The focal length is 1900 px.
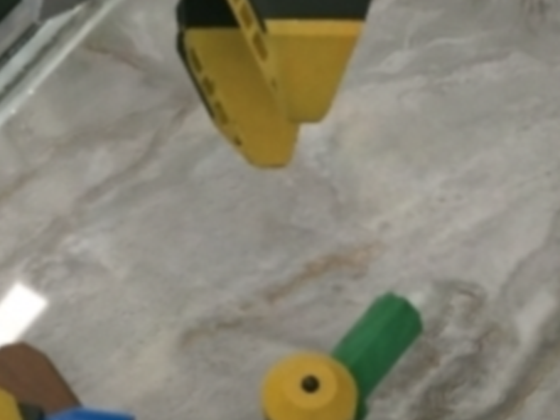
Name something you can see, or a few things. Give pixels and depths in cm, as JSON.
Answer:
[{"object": "bell", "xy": [313, 416], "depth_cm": 71.0}]

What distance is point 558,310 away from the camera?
1012 mm

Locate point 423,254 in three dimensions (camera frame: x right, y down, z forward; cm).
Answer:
(7.7, 2.4, 102.9)

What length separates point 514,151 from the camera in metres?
1.07

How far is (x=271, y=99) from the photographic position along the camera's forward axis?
28.98 inches

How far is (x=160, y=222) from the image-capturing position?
1.04 metres

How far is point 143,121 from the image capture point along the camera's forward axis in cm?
107.3

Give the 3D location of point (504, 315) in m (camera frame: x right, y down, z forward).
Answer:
(0.119, 0.056, 1.010)

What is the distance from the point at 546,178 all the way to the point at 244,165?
16.8cm

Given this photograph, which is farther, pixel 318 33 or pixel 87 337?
pixel 87 337

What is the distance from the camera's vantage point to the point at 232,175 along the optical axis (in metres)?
1.05

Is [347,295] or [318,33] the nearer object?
[318,33]

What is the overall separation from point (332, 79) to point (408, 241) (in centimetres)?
37.5

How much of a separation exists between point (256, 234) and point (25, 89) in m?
0.18

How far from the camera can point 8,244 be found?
3.369 feet

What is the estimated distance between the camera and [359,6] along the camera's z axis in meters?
0.66

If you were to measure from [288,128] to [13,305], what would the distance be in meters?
0.32
